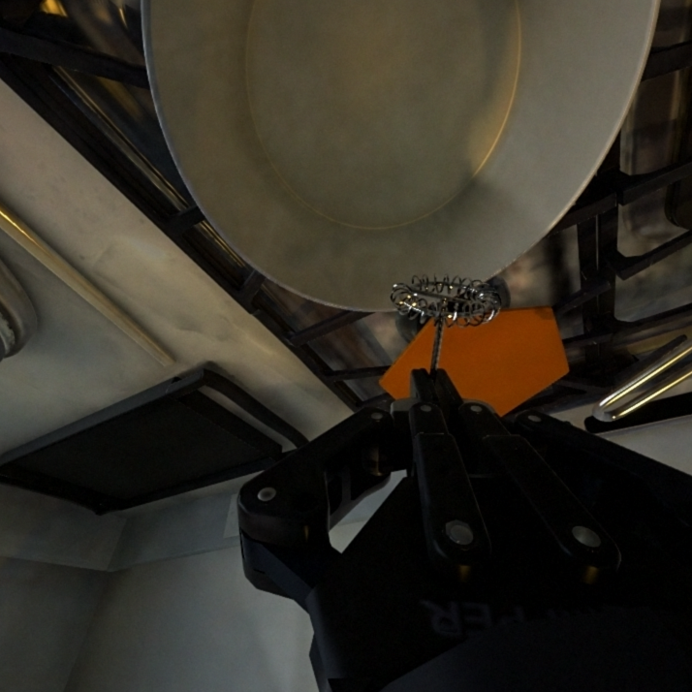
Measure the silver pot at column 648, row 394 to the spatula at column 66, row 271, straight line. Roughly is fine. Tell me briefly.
Close to 44 cm.
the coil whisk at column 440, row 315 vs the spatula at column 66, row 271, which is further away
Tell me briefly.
The spatula, by depth.
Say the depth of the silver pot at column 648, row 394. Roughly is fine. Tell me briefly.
Approximately 18 cm.
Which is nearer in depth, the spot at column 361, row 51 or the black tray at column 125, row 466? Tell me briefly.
The spot at column 361, row 51 is nearer the lens.
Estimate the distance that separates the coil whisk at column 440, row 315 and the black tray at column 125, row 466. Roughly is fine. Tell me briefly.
~63 cm
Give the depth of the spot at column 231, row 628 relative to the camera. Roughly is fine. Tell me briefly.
The depth is 53 cm.
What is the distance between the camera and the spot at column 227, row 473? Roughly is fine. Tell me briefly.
The spot at column 227, row 473 sits about 57 cm away.
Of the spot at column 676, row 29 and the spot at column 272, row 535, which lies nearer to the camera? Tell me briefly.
The spot at column 272, row 535 is closer.
